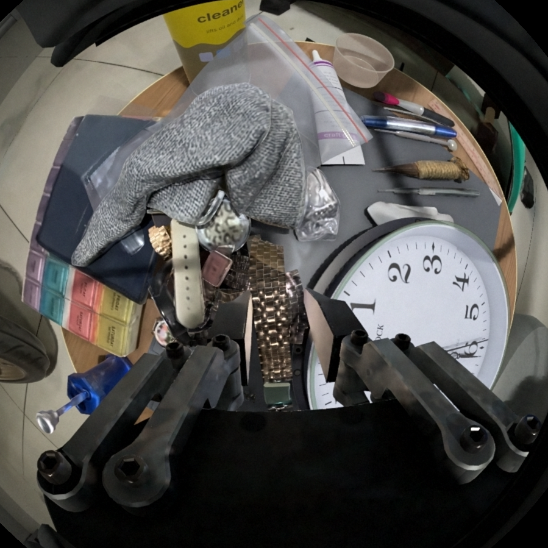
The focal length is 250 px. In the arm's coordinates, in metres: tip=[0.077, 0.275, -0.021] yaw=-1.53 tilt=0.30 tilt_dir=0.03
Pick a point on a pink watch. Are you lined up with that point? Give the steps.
Pink watch: at (214, 275)
Going straight down, the gripper lands at: (272, 284)
Gap right in the picture ≈ -0.043 m
Gap up in the picture ≈ 0.010 m
Picture right, in the arm's axes = (cos(yaw), sin(yaw)) = (cos(-1.53), sin(-1.53)) = (0.041, -0.999)
Picture up, in the arm's axes = (-sin(yaw), cos(yaw)) = (0.999, 0.041)
Move = gap right × picture right + gap up × picture up = -0.043 × (0.041, -0.999) + 0.010 × (0.999, 0.041) = (0.008, 0.043) m
New position = tip + move = (0.077, 0.275) + (0.008, 0.043) = (0.085, 0.318) m
Length of the move = √(0.008² + 0.043²) = 0.044 m
Lined up (within 0.02 m)? 0.044 ≥ 0.02, so no
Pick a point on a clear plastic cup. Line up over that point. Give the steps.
Clear plastic cup: at (356, 63)
Going straight down, the gripper lands at: (272, 284)
Gap right in the picture ≈ 0.110 m
Gap up in the picture ≈ 0.260 m
Picture right, in the arm's axes = (cos(yaw), sin(yaw)) = (cos(-1.53), sin(-1.53)) = (0.041, -0.999)
Picture up, in the arm's axes = (-sin(yaw), cos(yaw)) = (0.999, 0.041)
Move = gap right × picture right + gap up × picture up = 0.110 × (0.041, -0.999) + 0.260 × (0.999, 0.041) = (0.264, -0.099) m
New position = tip + move = (0.077, 0.275) + (0.264, -0.099) = (0.341, 0.176) m
Length of the move = √(0.264² + (-0.099)²) = 0.282 m
Lined up already (within 0.02 m)? 0.282 ≥ 0.02, so no
